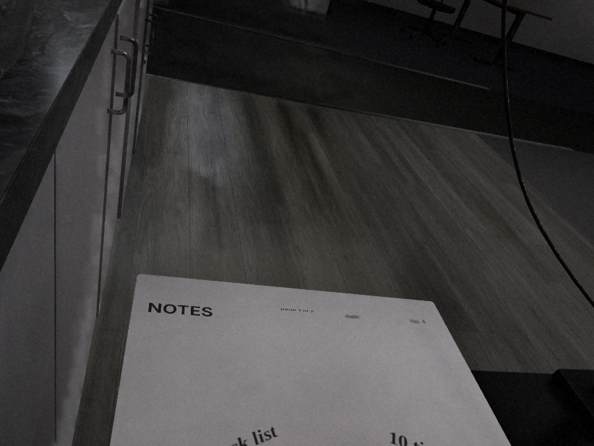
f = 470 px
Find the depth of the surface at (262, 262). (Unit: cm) 165.5 cm
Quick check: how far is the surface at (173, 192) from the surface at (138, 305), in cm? 154.3 cm
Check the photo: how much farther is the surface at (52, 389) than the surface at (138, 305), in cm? 18.7 cm
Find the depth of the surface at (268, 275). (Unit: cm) 160.7 cm
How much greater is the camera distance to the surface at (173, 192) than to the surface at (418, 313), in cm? 140.4 cm
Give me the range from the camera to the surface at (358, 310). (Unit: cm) 42.9 cm
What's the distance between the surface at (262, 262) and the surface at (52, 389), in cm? 112.0 cm
